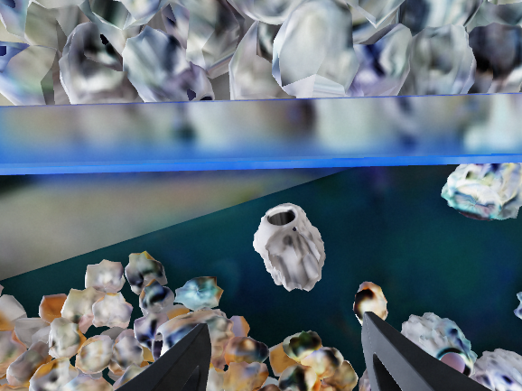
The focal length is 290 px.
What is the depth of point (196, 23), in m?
0.132
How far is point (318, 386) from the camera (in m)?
0.161
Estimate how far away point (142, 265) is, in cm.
17.4
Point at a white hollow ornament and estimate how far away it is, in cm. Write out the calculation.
Position in the image: (290, 265)
Edge pixels: (269, 209), (313, 287)
Size in pixels = √((313 - 269)² + (287 - 209)²) = 90 px
True size ≈ 4.8 cm
Distance = focal length · true size / size in pixels = 290 · 4.8 / 90 = 15.5 cm
